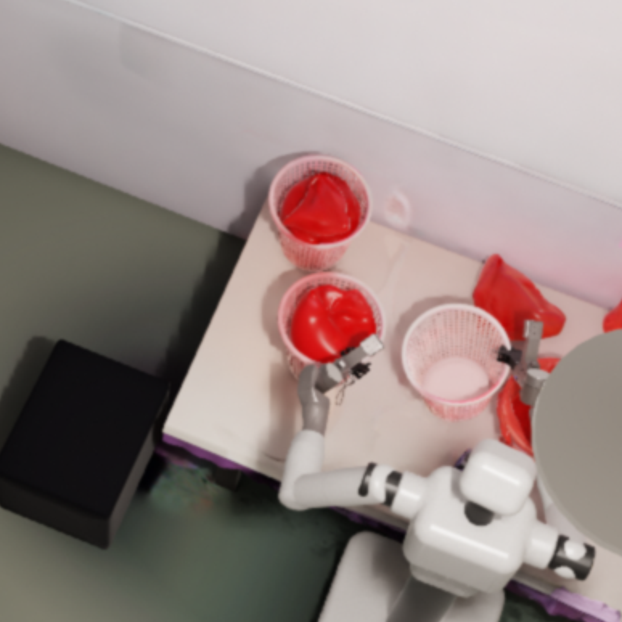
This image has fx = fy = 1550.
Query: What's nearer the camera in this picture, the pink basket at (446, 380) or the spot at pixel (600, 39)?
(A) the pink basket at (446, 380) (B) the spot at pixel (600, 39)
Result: (B) the spot at pixel (600, 39)
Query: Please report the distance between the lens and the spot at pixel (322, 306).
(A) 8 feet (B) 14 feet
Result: (B) 14 feet
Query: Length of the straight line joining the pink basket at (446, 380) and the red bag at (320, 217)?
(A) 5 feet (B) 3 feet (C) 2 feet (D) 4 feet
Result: (C) 2 feet
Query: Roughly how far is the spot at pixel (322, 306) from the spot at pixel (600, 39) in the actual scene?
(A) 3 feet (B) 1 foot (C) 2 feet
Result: (A) 3 feet
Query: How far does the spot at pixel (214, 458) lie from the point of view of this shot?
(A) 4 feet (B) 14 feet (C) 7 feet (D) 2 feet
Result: (B) 14 feet
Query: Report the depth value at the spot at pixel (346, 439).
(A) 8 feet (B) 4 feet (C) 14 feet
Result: (C) 14 feet
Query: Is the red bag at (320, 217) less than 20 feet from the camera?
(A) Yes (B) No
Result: (A) Yes
